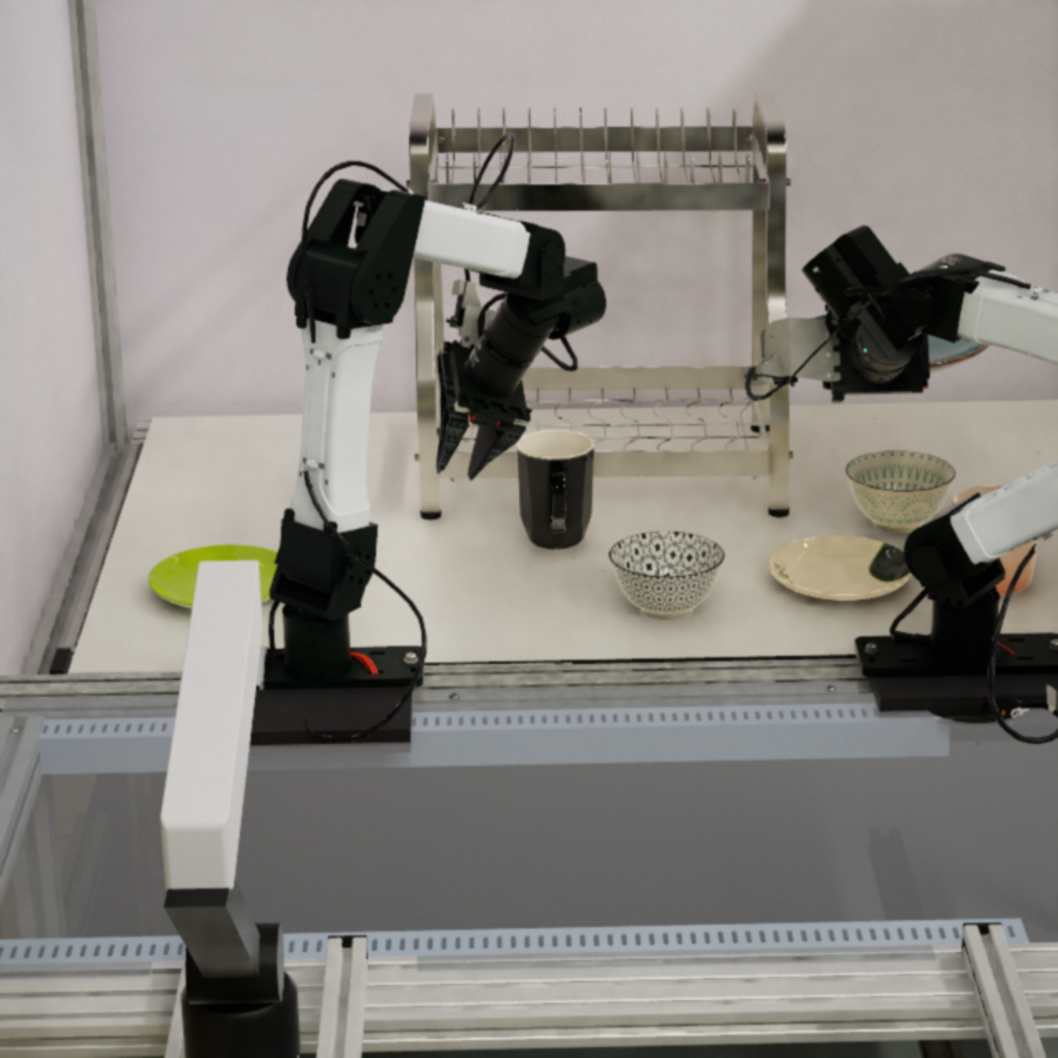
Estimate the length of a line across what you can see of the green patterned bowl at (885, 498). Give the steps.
Real size ≈ 10.4 cm
Edge pixels: (851, 491), (949, 491)
Size in pixels = 949 − 851 = 98 px
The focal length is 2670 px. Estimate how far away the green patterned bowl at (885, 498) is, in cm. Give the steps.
Distance from the camera = focal length × real size ÷ size in pixels = 2670 × 10.4 ÷ 98 = 283.3 cm
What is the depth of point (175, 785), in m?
1.575
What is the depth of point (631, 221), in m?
3.196
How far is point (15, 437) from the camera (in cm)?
269.0
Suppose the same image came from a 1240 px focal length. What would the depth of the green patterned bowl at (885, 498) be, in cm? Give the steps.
Distance from the camera = focal length × real size ÷ size in pixels = 1240 × 10.4 ÷ 98 = 131.6 cm
